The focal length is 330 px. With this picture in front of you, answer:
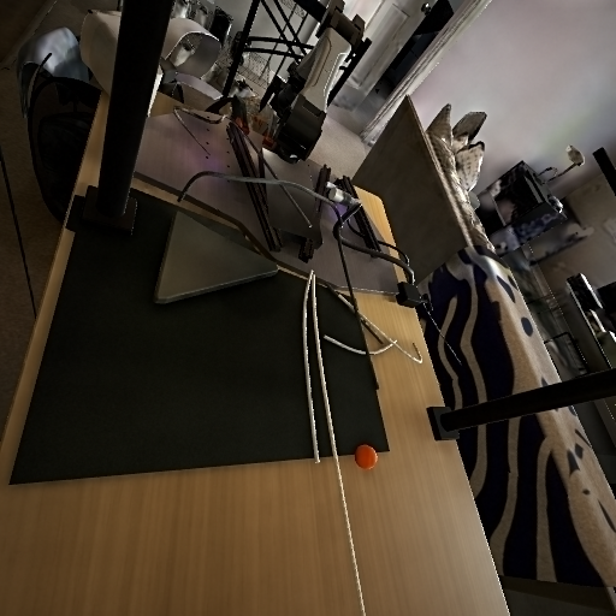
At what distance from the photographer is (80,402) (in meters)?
0.340

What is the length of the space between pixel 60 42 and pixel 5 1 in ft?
4.070

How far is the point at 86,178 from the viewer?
1.517ft

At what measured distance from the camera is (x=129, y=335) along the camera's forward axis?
39.7 centimetres

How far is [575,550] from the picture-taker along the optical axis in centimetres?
79.8

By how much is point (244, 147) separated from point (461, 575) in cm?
81.2

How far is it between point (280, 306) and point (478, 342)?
0.836 metres

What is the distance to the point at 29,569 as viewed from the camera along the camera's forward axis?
0.893 feet

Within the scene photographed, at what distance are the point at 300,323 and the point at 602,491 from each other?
0.996 metres

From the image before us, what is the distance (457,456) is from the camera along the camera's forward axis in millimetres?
626

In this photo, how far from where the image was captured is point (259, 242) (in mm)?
576

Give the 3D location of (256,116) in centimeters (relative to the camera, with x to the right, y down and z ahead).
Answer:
(-18.8, -70.6, 122.6)

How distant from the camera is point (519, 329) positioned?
1.083m

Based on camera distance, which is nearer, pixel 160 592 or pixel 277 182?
pixel 160 592

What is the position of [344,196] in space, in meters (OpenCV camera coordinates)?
(0.071, -0.216, 0.647)

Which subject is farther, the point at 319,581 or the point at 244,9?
the point at 244,9

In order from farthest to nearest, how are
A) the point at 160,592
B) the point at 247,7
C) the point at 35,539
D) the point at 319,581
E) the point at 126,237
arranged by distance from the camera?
the point at 247,7, the point at 126,237, the point at 319,581, the point at 160,592, the point at 35,539
